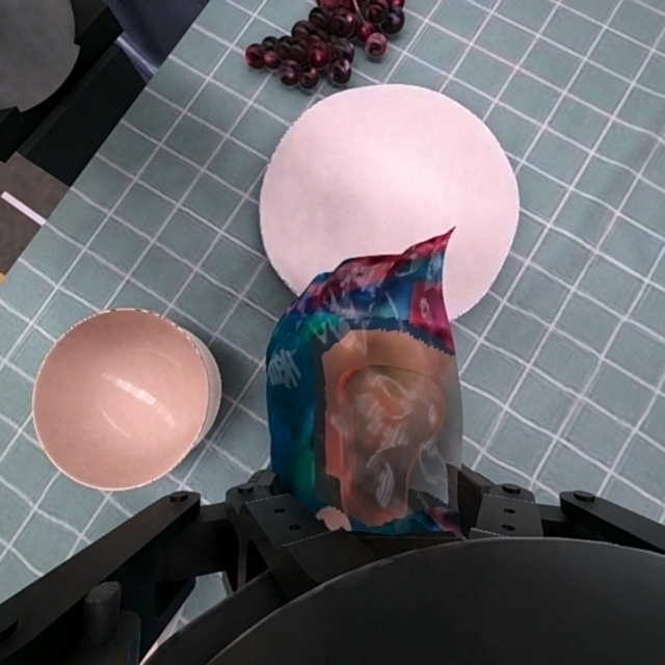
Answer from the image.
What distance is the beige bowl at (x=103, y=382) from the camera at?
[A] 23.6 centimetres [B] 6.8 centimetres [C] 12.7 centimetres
[A] 23.6 centimetres
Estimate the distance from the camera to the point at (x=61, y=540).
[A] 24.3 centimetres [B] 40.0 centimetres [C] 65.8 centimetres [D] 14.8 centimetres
[A] 24.3 centimetres
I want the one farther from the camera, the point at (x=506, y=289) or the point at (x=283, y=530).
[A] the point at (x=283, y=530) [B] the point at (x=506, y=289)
[B] the point at (x=506, y=289)
